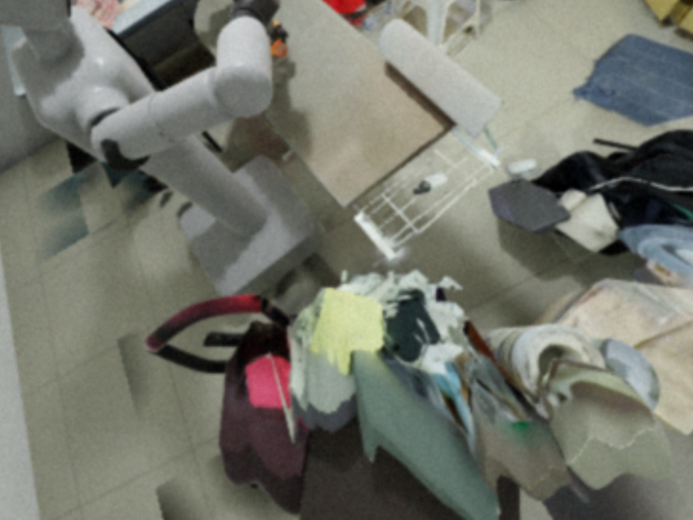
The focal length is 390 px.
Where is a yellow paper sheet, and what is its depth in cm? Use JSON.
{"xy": [345, 320], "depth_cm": 88.0}
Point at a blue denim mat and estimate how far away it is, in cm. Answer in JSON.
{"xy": [642, 86], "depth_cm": 167.7}
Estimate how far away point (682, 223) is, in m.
1.26
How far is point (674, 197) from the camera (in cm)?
124.0
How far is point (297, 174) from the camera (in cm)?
199.3
